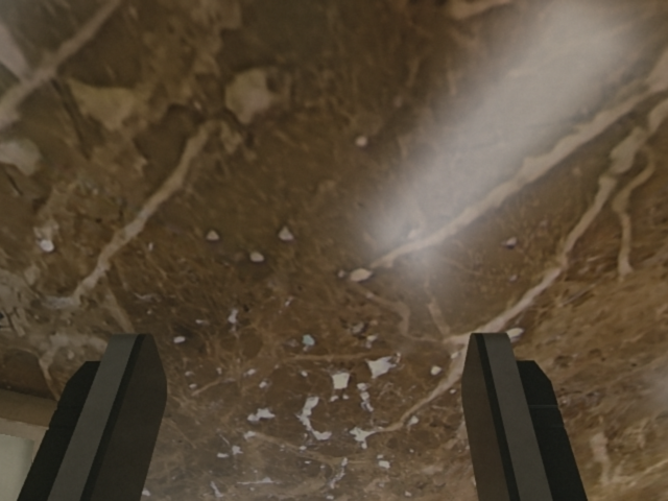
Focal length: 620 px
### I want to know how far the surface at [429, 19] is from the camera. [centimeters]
around 13.6 cm

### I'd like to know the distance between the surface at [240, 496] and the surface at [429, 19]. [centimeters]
around 22.0 cm

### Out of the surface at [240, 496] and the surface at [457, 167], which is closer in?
the surface at [457, 167]

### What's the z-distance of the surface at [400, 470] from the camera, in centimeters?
around 26.0 cm

